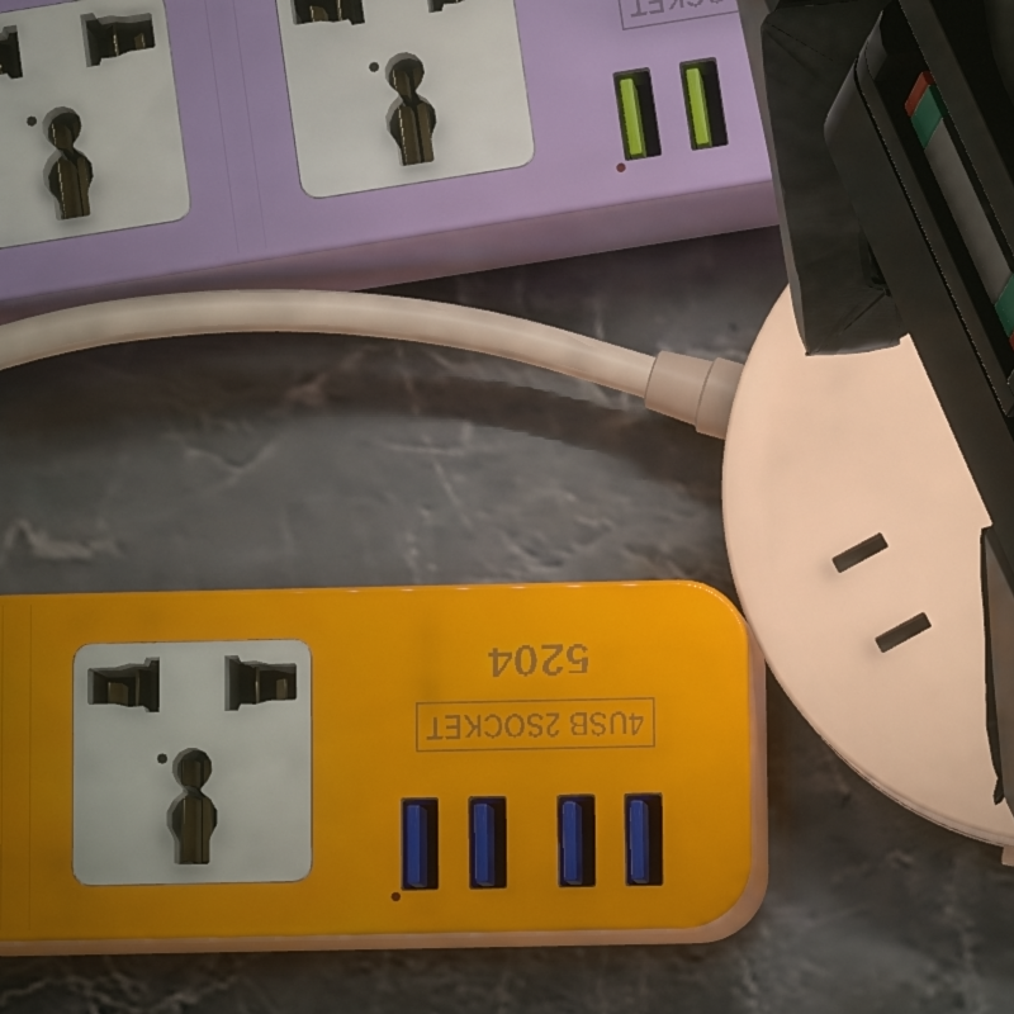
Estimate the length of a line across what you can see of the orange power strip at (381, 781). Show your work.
Real span ≈ 5.1 cm
Edge pixels: (378, 587), (385, 949)
Span in pixels = √((385 - 378)² + (949 - 587)²) = 362 px
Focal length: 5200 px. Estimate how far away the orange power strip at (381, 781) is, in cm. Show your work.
Distance = focal length · real span / span in pixels = 5200 · 5.1 / 362 = 73.3 cm
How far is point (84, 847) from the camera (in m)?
0.727
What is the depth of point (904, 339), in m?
0.731
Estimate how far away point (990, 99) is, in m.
0.513
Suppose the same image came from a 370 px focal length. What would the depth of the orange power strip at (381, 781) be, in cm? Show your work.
Distance = focal length · real span / span in pixels = 370 · 5.1 / 362 = 5.2 cm
